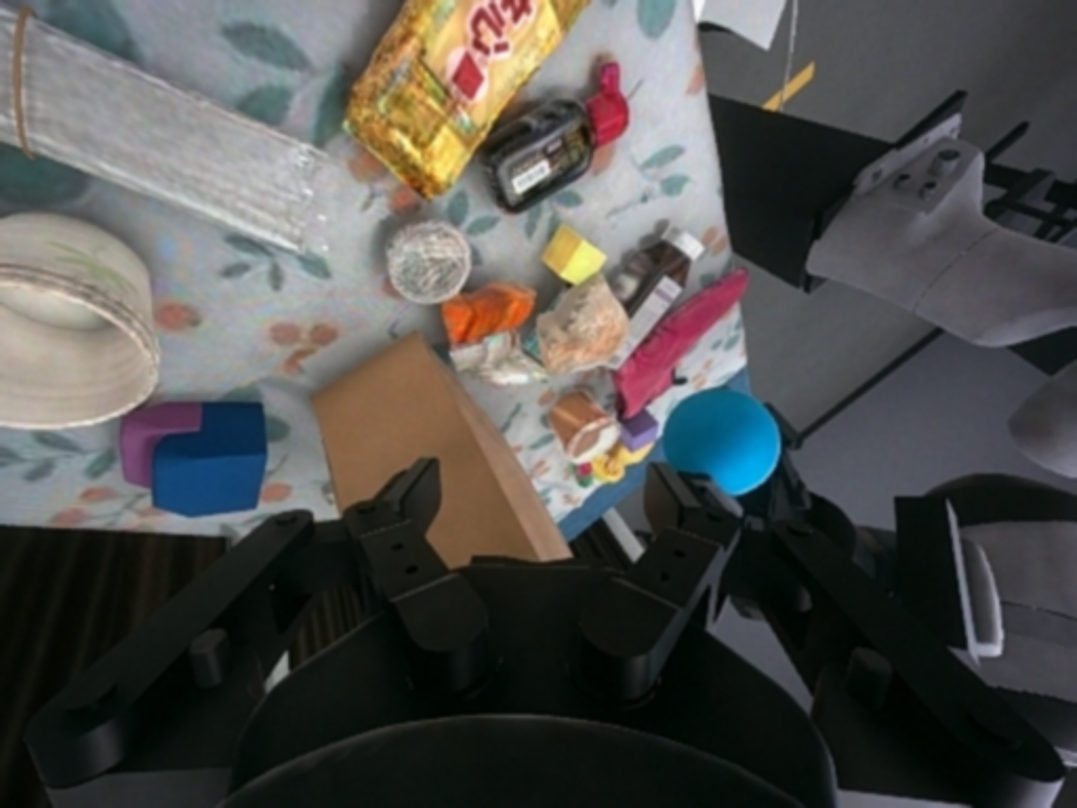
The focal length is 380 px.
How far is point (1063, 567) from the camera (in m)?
0.246
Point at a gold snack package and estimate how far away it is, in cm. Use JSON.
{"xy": [432, 51], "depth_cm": 18.0}
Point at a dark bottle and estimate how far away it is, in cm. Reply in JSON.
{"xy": [550, 133], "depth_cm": 24.2}
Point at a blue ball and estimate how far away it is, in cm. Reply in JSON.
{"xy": [724, 421], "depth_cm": 19.5}
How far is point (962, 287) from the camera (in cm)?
42.7
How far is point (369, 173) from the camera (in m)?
0.236
